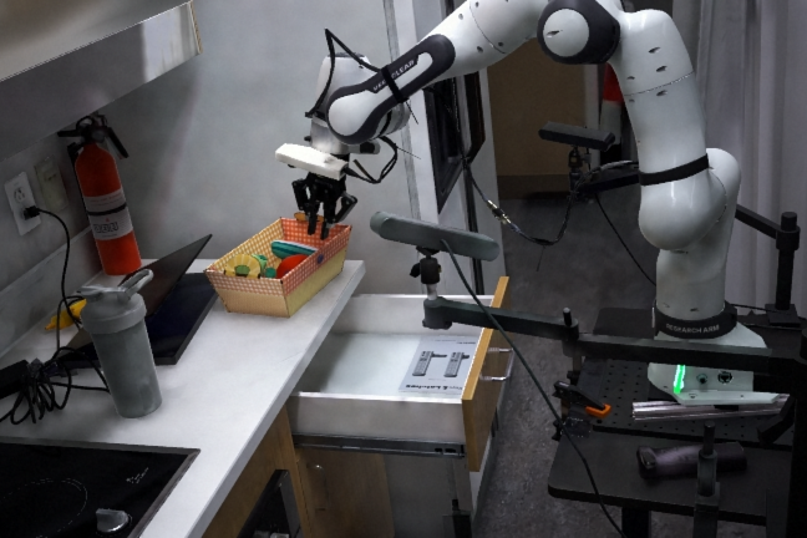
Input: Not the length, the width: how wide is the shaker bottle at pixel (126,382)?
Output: Approximately 0.08 m
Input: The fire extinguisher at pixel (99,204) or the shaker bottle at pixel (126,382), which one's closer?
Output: The shaker bottle
